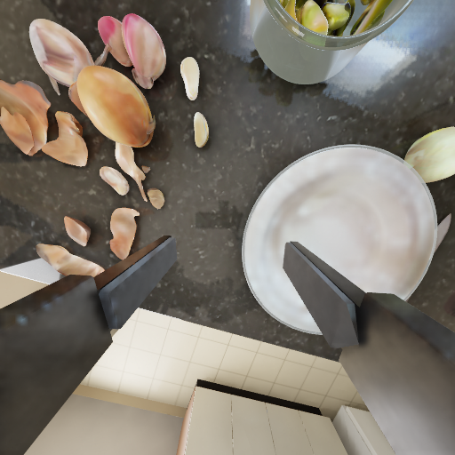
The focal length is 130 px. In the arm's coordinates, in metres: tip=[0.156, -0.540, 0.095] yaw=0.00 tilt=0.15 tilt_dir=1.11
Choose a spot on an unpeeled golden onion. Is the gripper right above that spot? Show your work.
Unpeeled golden onion: at (115, 92)
Where the gripper would land: (226, 226)
Error right in the picture ≈ -0.095 m
Error up in the picture ≈ 0.114 m
Picture right, in the arm's axes = (cos(yaw), sin(yaw)) = (cos(0.00), sin(0.00)) = (1.000, 0.000)
Picture up, in the arm's axes = (-sin(yaw), cos(yaw)) = (0.000, 1.000)
Move = error right × picture right + error up × picture up = -0.095 × (1.000, 0.000) + 0.114 × (0.000, 1.000) = (-0.095, 0.114) m
Goal = tip + move = (0.156, -0.540) + (-0.095, 0.114) = (0.061, -0.426) m
Length of the move = √((-0.095)² + 0.114²) = 0.148 m
Lined up (within 0.02 m)? 0.148 ≥ 0.02, so no
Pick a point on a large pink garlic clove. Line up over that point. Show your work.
Large pink garlic clove: at (144, 58)
Where the gripper would land: (226, 226)
Error right in the picture ≈ -0.084 m
Error up in the picture ≈ 0.163 m
Picture right, in the arm's axes = (cos(yaw), sin(yaw)) = (cos(0.00), sin(0.00)) = (1.000, 0.000)
Picture up, in the arm's axes = (-sin(yaw), cos(yaw)) = (0.000, 1.000)
Move = error right × picture right + error up × picture up = -0.084 × (1.000, 0.000) + 0.163 × (0.000, 1.000) = (-0.084, 0.163) m
Goal = tip + move = (0.156, -0.540) + (-0.084, 0.163) = (0.072, -0.377) m
Length of the move = √((-0.084)² + 0.163²) = 0.183 m
Already lined up (within 0.02 m)? 0.183 ≥ 0.02, so no
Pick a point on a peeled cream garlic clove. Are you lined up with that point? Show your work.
Peeled cream garlic clove: at (203, 126)
Where the gripper would land: (226, 226)
Error right in the picture ≈ -0.029 m
Error up in the picture ≈ 0.111 m
Picture right, in the arm's axes = (cos(yaw), sin(yaw)) = (cos(0.00), sin(0.00)) = (1.000, 0.000)
Picture up, in the arm's axes = (-sin(yaw), cos(yaw)) = (0.000, 1.000)
Move = error right × picture right + error up × picture up = -0.029 × (1.000, 0.000) + 0.111 × (0.000, 1.000) = (-0.029, 0.111) m
Goal = tip + move = (0.156, -0.540) + (-0.029, 0.111) = (0.127, -0.429) m
Length of the move = √((-0.029)² + 0.111²) = 0.115 m
Lined up (within 0.02 m)? 0.115 ≥ 0.02, so no
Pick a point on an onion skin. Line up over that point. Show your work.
Onion skin: at (78, 154)
Where the gripper would land: (226, 226)
Error right in the picture ≈ -0.175 m
Error up in the picture ≈ 0.080 m
Picture right, in the arm's axes = (cos(yaw), sin(yaw)) = (cos(0.00), sin(0.00)) = (1.000, 0.000)
Picture up, in the arm's axes = (-sin(yaw), cos(yaw)) = (0.000, 1.000)
Move = error right × picture right + error up × picture up = -0.175 × (1.000, 0.000) + 0.080 × (0.000, 1.000) = (-0.175, 0.080) m
Goal = tip + move = (0.156, -0.540) + (-0.175, 0.080) = (-0.019, -0.460) m
Length of the move = √((-0.175)² + 0.080²) = 0.192 m
Already lined up (within 0.02 m)? 0.192 ≥ 0.02, so no
